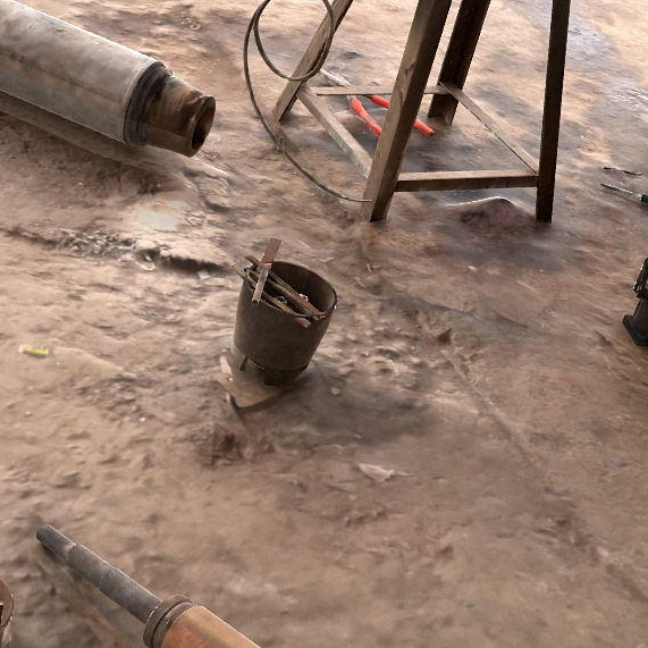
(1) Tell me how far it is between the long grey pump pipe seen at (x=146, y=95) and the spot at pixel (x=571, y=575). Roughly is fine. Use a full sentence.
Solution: The Euclidean distance from the long grey pump pipe seen at (x=146, y=95) to the spot at pixel (x=571, y=575) measures 1.0 m.
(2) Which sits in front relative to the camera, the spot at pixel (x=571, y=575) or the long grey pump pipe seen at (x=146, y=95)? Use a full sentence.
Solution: Looking at the spot at pixel (x=571, y=575) and the long grey pump pipe seen at (x=146, y=95), what sits nearer the lens is the spot at pixel (x=571, y=575).
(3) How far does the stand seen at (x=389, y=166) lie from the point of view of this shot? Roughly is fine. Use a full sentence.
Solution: In camera coordinates, the stand seen at (x=389, y=166) has a depth of 2.5 m.
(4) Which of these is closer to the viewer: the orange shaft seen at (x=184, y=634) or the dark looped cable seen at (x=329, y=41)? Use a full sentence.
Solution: The orange shaft seen at (x=184, y=634) and the dark looped cable seen at (x=329, y=41) differ in depth, and the closer of them is the orange shaft.
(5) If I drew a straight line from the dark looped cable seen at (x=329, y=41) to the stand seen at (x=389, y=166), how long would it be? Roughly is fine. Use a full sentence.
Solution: The segment joining the dark looped cable seen at (x=329, y=41) and the stand seen at (x=389, y=166) has a length of 0.2 m.
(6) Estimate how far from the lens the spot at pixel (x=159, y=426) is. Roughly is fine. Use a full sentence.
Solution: The spot at pixel (x=159, y=426) lies at roughly 2.0 m from the camera.
